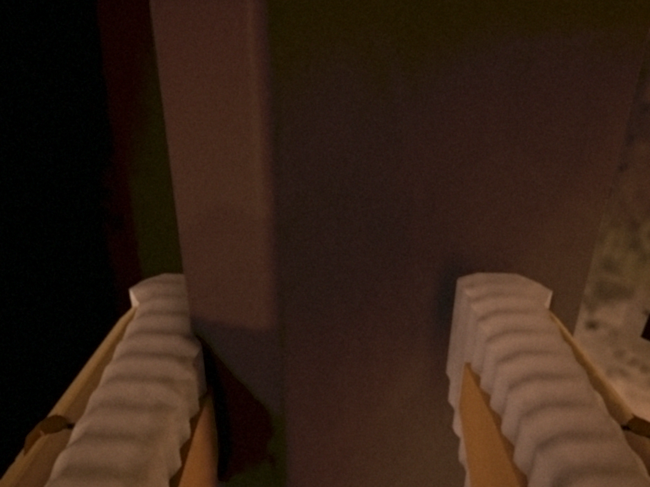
Report the depth value at the surface at (509, 166). Use a full sentence.

The camera is separated from the surface at (509, 166) by 13.5 centimeters.

Report the depth value at the surface at (129, 194). Use a full sentence.

The camera is separated from the surface at (129, 194) by 33.5 centimeters.

Report the depth value at the surface at (132, 476). Use a full sentence.

The camera is separated from the surface at (132, 476) by 7.6 centimeters.

Report the depth value at the surface at (331, 212). Use a full sentence.

The camera is separated from the surface at (331, 212) by 9.3 centimeters.

Report the depth value at the surface at (539, 176). Use a full sentence.

The camera is separated from the surface at (539, 176) by 15.0 centimeters.

Report the depth value at the surface at (176, 334). Use a full sentence.

The camera is separated from the surface at (176, 334) by 10.3 centimeters.

What is the depth value of the surface at (589, 387)? Use a full sentence.

Measured from the camera, the surface at (589, 387) is 9.1 centimeters away.

